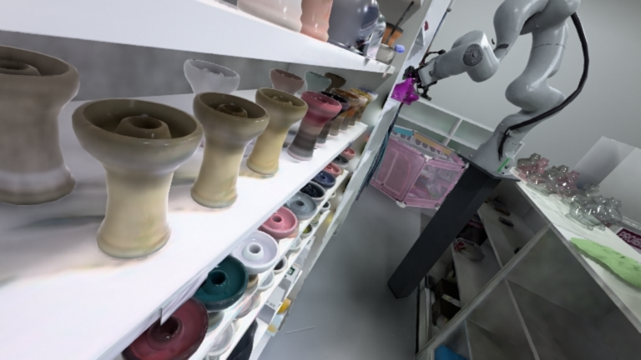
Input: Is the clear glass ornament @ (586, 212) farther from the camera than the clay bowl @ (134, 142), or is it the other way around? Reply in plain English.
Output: Seen from the camera, of the clear glass ornament @ (586, 212) and the clay bowl @ (134, 142) the further one is the clear glass ornament.
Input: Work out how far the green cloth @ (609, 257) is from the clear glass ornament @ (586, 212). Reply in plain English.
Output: The clear glass ornament @ (586, 212) lies at a distance from the green cloth @ (609, 257) of about 305 mm.
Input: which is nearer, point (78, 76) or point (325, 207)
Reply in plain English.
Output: Out of point (78, 76) and point (325, 207), closest to the camera is point (78, 76).
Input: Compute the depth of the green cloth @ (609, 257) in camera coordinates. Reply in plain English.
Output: From where the picture was taken, the green cloth @ (609, 257) is about 699 mm away.
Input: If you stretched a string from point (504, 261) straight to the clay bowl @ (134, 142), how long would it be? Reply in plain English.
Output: The estimated distance from the clay bowl @ (134, 142) to point (504, 261) is 1326 mm.
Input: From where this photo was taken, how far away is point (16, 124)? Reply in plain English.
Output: The photo places point (16, 124) at a depth of 152 mm.
